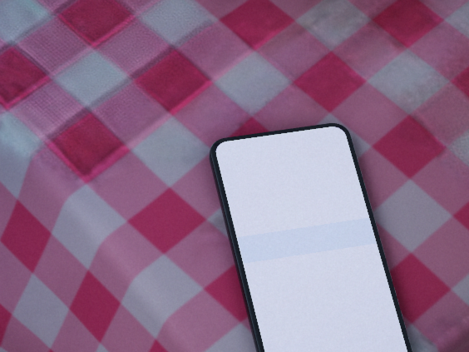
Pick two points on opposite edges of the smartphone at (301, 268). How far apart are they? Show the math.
Physical span ≈ 8.0 cm
Opposite edges: (239, 284), (383, 248)
Span in pixels = √((383 − 239)² + (284 − 248)²) = 148 px
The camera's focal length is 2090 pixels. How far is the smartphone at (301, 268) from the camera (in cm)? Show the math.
Distance = focal length × physical span / span in pixels = 2090 × 8.0 / 148 = 113.0 cm
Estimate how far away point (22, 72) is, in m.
1.146
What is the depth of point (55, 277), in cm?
113.2
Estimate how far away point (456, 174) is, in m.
1.138
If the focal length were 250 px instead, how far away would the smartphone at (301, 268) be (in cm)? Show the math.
Distance = focal length × physical span / span in pixels = 250 × 8.0 / 148 = 13.5 cm
